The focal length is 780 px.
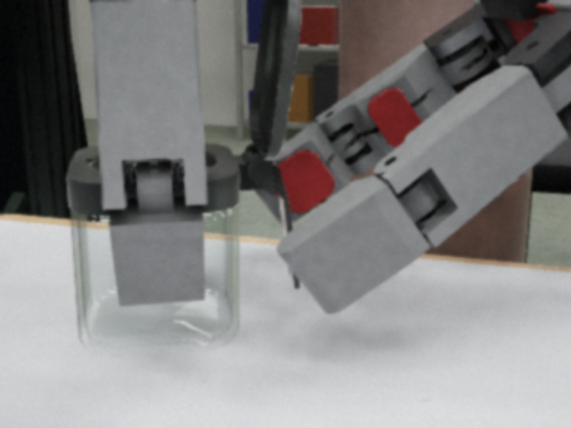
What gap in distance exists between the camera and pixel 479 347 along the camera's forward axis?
1.163 feet

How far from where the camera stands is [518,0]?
1.130 feet

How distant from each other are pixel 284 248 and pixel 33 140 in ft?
4.527

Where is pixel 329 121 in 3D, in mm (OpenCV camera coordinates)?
(24, -50, 421)

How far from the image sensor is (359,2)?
561 millimetres

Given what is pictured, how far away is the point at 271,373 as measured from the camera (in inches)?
13.05

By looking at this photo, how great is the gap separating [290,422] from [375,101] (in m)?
0.187

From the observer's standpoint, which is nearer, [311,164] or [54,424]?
[54,424]

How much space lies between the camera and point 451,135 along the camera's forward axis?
0.303m

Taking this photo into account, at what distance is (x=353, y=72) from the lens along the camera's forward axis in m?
0.580

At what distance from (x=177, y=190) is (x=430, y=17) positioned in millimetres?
308

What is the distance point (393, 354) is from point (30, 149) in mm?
1367

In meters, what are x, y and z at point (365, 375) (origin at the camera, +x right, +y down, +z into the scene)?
(0.034, 0.069, 0.329)

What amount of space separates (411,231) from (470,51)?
14.3 cm

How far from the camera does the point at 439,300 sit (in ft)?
1.338

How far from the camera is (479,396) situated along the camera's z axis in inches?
12.25

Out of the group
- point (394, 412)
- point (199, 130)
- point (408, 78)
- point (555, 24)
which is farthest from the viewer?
point (408, 78)

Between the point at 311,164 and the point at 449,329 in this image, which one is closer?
the point at 449,329

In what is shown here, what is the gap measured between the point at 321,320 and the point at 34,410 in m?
0.143

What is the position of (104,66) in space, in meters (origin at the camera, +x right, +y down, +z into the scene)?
(-0.063, -0.051, 0.270)

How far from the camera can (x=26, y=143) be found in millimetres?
1576

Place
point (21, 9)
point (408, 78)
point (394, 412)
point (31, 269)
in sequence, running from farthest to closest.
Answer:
1. point (21, 9)
2. point (31, 269)
3. point (408, 78)
4. point (394, 412)
